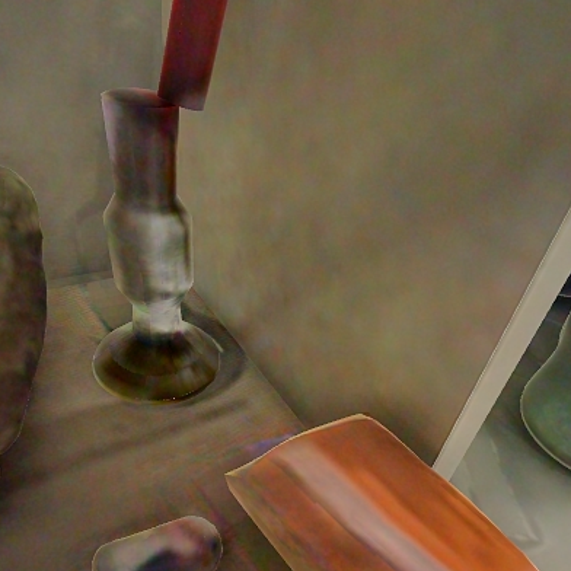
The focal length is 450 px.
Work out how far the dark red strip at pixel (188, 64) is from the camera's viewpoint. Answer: Around 13.9 centimeters
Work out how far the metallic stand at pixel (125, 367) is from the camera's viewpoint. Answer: Around 17.5 centimeters
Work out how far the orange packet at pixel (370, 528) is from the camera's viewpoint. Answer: Around 9.6 centimeters
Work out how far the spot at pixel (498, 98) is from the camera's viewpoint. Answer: Around 9.1 centimeters
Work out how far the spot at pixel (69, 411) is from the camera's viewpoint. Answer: Around 16.4 centimeters
